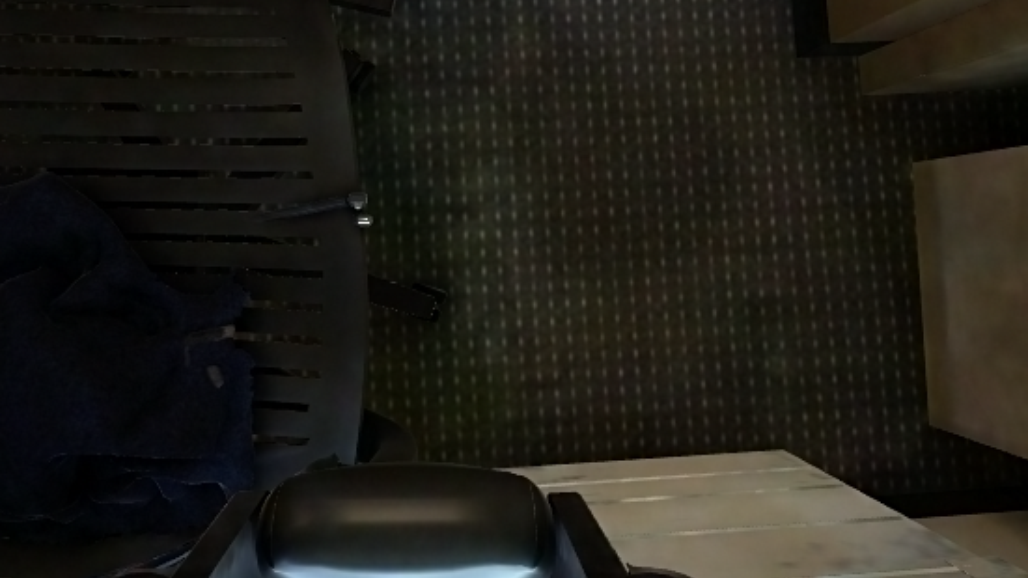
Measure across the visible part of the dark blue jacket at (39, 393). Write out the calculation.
Real span ≈ 26.7 cm
Edges: (13, 184), (59, 542)
Span in pixels = √((59 − 13)² + (542 − 184)²) = 361 px
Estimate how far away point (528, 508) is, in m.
0.112
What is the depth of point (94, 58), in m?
0.506
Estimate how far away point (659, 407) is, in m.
0.918
